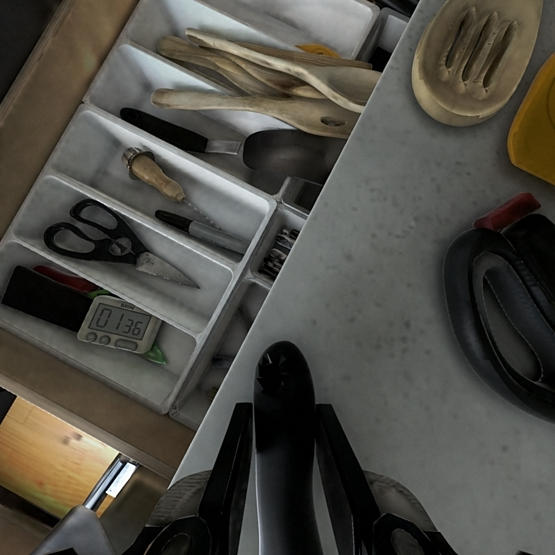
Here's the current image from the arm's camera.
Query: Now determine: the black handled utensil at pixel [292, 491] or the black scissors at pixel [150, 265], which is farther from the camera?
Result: The black scissors
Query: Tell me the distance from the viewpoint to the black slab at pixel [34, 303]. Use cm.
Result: About 22.9 centimeters
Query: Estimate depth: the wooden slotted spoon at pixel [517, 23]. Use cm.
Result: About 9.8 centimeters
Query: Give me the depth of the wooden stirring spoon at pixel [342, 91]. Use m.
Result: About 0.182 meters
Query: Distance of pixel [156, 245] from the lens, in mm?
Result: About 258 millimeters
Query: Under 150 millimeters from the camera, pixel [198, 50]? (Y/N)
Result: N
